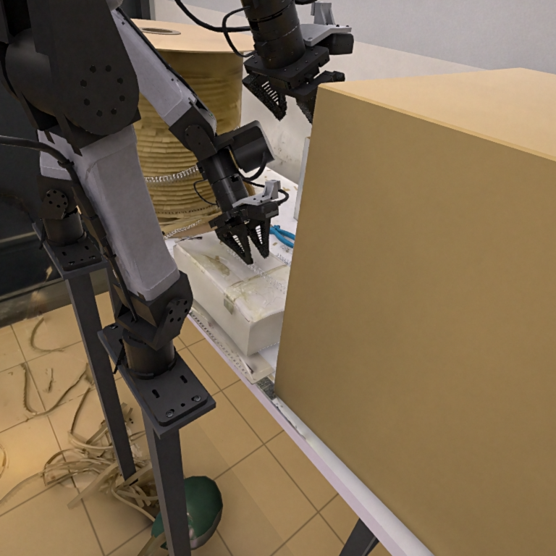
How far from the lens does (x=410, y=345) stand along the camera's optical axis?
38.8 centimetres

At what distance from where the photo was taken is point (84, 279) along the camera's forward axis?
81.2 centimetres

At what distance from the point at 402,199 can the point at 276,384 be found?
39.2 cm

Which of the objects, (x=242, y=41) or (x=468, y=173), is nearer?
(x=468, y=173)

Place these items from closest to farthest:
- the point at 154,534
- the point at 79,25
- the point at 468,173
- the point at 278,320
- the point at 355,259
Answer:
the point at 79,25 < the point at 468,173 < the point at 355,259 < the point at 278,320 < the point at 154,534

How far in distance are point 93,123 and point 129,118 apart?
0.032 meters

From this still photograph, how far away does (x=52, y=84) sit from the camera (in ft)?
0.874

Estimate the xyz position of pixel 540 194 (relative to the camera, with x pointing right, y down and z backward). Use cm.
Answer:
(17.6, -5.6, -25.8)

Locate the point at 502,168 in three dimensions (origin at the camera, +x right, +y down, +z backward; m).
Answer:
(0.157, -0.077, -0.270)

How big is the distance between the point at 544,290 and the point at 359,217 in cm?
16.6

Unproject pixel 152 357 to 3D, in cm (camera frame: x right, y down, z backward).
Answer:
(-16.3, 10.4, -49.9)

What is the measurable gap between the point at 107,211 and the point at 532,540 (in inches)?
19.76

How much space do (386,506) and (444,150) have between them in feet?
1.518

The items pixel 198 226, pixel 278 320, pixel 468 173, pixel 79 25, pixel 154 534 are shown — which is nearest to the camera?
pixel 79 25

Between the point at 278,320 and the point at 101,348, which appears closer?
the point at 278,320

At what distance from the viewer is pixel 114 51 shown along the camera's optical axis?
278mm

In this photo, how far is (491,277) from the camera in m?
0.303

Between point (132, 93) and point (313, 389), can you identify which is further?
point (313, 389)

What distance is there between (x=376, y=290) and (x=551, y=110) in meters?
0.241

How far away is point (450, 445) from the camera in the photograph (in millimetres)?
394

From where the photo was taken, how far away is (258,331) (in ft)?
2.189

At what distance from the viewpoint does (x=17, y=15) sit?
0.946 feet

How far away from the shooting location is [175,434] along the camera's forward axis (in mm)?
644
